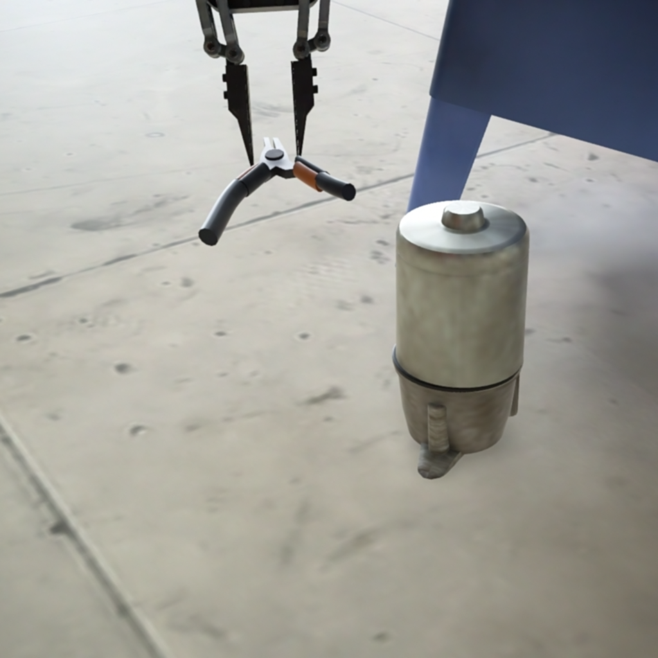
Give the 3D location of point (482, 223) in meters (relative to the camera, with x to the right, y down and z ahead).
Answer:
(0.066, -0.045, 0.502)

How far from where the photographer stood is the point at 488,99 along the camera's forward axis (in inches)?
24.61

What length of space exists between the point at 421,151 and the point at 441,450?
211 mm

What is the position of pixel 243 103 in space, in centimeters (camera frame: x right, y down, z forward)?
(-5.0, -13.2, 68.3)

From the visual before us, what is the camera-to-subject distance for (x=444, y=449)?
0.536 meters

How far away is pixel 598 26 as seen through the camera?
0.565 meters

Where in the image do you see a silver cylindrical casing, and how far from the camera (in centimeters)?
(468, 283), 48.9 centimeters

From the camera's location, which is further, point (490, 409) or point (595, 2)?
point (595, 2)

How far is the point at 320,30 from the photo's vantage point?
2.218 ft

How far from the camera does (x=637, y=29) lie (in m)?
0.551

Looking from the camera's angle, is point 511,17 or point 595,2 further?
point 511,17

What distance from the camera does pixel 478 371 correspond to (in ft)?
1.677

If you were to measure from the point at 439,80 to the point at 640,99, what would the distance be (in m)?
0.127

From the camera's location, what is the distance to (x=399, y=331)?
52.5 cm

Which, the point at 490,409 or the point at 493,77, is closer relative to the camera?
the point at 490,409

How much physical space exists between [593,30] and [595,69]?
18 mm

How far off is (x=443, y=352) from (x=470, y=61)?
197 millimetres

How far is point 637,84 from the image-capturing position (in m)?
0.558
